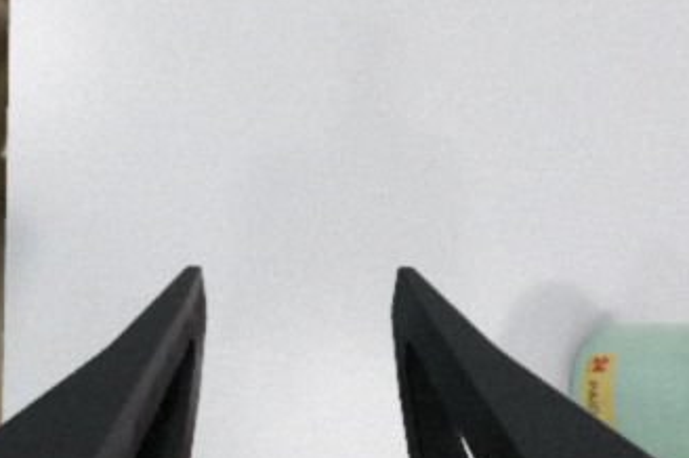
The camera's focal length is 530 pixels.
- Do you need to move left to be aligned with the spot at pixel (246, 391)? Return a boolean.
- true
- how far in front of the tool tip is the spot at pixel (152, 204), along the approach
Report lengths in centimeters.
- roughly 10.3 centimeters
- Relative to the gripper, how far over to the left or right is the spot at pixel (152, 204)? Report lengths in centimeters.
- 6.0 centimeters to the left
- How deep is the spot at pixel (513, 133) relative to the fingertips, in the gripper's pointing direction? Report lengths in centimeters.
- roughly 20.0 centimeters
- Side of the spot at pixel (513, 133) with respect to the end effector: left or right?
- right
- how much further forward from the jaw tips to the spot at pixel (246, 391)
Report lengths in centimeters.
- roughly 5.6 centimeters
